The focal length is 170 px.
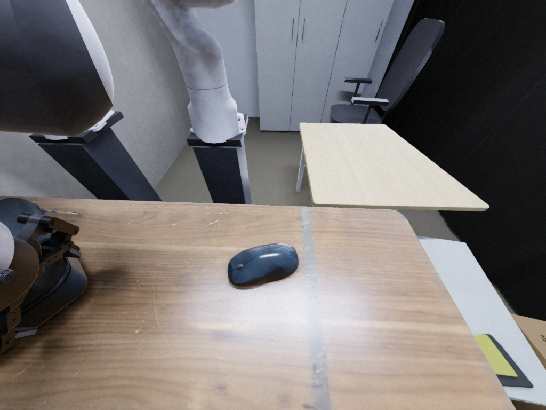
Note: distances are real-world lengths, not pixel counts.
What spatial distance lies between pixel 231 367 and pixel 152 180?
72.37 inches

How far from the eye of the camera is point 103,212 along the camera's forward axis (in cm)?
37.4

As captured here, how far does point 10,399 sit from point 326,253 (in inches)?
17.19

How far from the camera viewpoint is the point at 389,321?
9.84 inches

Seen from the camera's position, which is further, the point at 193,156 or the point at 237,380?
the point at 193,156

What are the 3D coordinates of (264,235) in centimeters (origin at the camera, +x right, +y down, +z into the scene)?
(-1.6, 6.0, 34.2)

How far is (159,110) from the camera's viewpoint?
170.3 centimetres

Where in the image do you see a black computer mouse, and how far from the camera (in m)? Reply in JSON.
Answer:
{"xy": [259, 264], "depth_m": 0.263}

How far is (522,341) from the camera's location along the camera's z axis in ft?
2.226

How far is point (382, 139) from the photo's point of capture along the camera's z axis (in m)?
1.095

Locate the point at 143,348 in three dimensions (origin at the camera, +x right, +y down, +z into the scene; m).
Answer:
(-0.171, 0.189, 0.227)

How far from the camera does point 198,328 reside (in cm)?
24.2

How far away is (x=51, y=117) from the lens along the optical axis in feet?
0.332

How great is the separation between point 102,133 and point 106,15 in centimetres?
129.0

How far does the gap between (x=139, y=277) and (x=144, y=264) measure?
0.074 ft

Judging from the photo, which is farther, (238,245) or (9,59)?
(238,245)

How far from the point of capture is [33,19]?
0.080m

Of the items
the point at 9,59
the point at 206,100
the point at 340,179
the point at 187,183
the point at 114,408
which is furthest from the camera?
the point at 187,183
